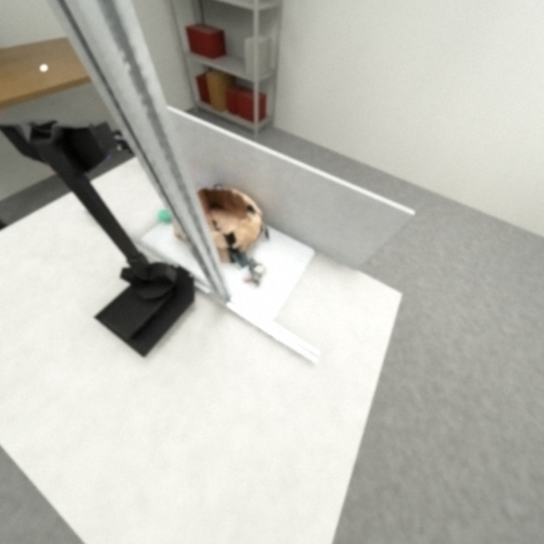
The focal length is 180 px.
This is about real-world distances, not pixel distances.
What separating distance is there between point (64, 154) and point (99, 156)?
0.04 m

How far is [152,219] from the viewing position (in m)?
0.66

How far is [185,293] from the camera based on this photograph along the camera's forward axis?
490 mm

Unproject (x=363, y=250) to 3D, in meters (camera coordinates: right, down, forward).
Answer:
(0.277, -0.060, 0.539)

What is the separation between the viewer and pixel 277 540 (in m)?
0.32

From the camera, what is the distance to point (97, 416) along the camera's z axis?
15.12 inches

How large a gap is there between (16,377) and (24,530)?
3.429ft

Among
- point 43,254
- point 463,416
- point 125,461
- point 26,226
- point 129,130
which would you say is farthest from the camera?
point 463,416

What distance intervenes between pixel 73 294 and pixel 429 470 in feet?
5.90

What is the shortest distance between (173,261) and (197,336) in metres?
0.24

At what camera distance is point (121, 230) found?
33.3 centimetres

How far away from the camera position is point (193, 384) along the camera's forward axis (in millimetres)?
428

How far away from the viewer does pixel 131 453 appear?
36.0cm

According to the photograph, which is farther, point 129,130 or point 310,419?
point 310,419

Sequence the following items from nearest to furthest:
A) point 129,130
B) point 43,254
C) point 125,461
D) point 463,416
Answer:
point 129,130 < point 125,461 < point 43,254 < point 463,416

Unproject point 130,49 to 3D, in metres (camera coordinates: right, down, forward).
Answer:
(-0.087, -0.136, 0.114)

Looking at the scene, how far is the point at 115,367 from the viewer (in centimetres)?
43.2

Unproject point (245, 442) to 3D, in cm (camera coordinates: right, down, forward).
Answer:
(-6.0, 38.5, 38.4)

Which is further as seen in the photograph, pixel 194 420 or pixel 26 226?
pixel 26 226

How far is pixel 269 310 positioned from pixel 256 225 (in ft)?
0.86

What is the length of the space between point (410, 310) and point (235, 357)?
4.843ft

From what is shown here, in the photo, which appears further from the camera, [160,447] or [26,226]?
[26,226]

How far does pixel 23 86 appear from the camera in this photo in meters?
1.05
